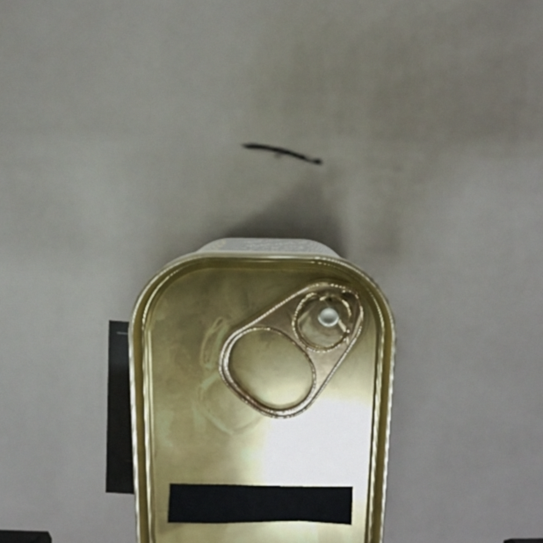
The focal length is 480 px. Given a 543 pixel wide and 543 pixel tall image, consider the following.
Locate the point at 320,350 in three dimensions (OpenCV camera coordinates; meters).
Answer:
(0.010, 0.017, 0.102)

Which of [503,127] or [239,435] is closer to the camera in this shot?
[239,435]

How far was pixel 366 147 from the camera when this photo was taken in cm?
14.2

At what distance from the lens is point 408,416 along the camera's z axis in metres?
0.157

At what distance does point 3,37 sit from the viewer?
137 millimetres

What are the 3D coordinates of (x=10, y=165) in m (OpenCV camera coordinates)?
(-0.078, -0.032, 0.144)

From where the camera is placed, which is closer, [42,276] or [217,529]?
[217,529]

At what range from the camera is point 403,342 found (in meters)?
0.153

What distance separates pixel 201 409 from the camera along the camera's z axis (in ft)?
0.347

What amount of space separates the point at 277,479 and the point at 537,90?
0.423 ft

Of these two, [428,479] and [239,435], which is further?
[428,479]

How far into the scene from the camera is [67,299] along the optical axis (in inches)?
5.95

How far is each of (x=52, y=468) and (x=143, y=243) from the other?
0.084 metres

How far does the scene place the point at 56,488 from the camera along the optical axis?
0.535 feet

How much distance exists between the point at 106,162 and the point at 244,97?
0.045m

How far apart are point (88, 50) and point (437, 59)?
0.330 ft

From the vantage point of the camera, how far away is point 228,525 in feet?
0.364

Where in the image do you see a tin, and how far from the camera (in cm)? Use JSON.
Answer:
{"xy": [258, 318], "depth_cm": 10.0}
